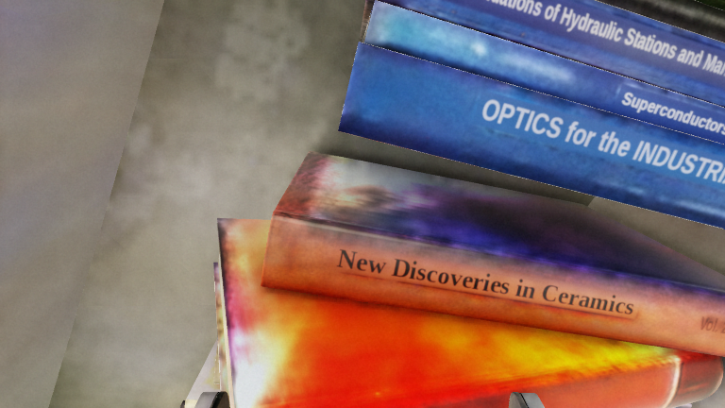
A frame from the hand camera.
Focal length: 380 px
Prompt: If you stretched a string from the salmon book near (x=500, y=258) straight to pixel (x=445, y=193), how long would it be?
Response: Around 9.7 cm, point to point.

Prompt: If I'm looking through this camera, how far away is pixel (x=573, y=183)?
Response: Estimated at 12.2 cm.

Prompt: Taking 10 cm as the threshold, is the salmon book near (x=500, y=258) beyond it from the camera?
Response: Yes.

Prompt: Who's farther from the camera here, pixel (x=714, y=294) or pixel (x=159, y=63)?
Response: Pixel (x=159, y=63), I'd say.

Prompt: Depth comparison between pixel (x=576, y=388) and pixel (x=445, y=193): which is farther?
Response: Looks like pixel (x=445, y=193).

Prompt: Who is nearer to the camera, pixel (x=431, y=233) or pixel (x=152, y=110)?
Response: Pretty sure it's pixel (x=431, y=233).

